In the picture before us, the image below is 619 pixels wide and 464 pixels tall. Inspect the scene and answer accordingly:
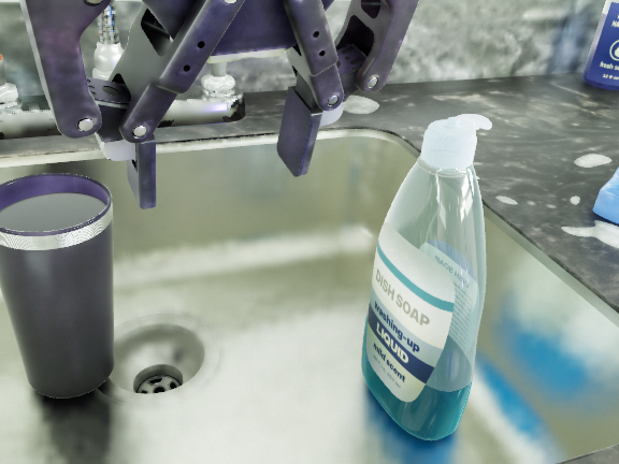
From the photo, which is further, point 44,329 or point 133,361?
point 133,361

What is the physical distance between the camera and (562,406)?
1.334 ft

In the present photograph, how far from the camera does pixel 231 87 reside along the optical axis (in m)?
0.572

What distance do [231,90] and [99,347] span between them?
0.930 ft

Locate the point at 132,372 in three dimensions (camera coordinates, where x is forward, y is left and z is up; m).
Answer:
(0.525, 0.165, -0.131)

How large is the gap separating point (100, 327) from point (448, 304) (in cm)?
25.9

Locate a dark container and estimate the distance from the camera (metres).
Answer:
(73, 320), 0.406 metres

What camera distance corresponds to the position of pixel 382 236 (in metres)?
0.408

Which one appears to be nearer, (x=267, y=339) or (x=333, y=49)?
(x=333, y=49)

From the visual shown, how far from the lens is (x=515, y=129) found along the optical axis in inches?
23.90

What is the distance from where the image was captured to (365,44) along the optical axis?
0.245 meters

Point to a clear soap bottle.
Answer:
(414, 308)

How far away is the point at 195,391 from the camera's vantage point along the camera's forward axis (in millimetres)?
467

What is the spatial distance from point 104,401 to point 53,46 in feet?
1.174

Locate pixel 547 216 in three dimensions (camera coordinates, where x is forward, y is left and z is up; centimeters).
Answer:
(44.9, -18.5, 1.2)

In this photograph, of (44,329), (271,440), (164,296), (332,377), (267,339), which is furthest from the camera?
(164,296)

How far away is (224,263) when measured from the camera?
1.976ft

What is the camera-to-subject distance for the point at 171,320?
1.775 feet

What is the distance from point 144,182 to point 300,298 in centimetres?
36.9
